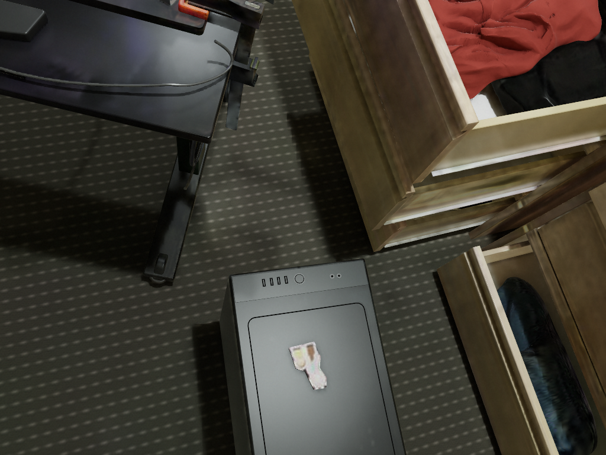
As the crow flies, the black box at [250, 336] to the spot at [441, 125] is 1.4 feet.
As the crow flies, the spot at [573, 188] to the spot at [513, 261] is 0.9 feet.
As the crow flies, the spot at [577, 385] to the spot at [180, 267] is 3.3 feet.
